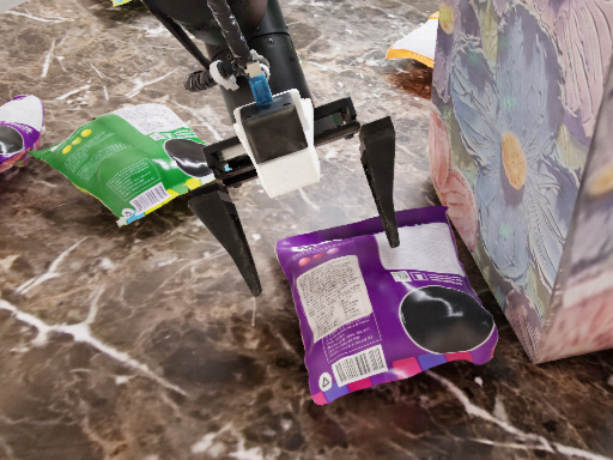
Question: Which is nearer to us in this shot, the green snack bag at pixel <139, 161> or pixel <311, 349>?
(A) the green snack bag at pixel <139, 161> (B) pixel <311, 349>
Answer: (B) pixel <311, 349>

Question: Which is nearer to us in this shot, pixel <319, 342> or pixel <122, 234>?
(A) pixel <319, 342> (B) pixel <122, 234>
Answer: (A) pixel <319, 342>

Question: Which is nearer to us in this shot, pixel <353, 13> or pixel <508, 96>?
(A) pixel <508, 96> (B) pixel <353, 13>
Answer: (A) pixel <508, 96>

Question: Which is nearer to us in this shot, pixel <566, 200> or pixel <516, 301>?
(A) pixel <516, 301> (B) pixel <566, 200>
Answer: (B) pixel <566, 200>

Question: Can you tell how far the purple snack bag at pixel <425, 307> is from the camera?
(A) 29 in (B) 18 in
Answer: (B) 18 in

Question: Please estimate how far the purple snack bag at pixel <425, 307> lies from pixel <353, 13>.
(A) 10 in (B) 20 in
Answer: (B) 20 in

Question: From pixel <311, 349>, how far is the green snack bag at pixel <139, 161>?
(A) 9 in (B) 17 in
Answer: (A) 9 in

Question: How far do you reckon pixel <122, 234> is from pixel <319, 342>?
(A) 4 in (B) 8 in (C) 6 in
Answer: (B) 8 in

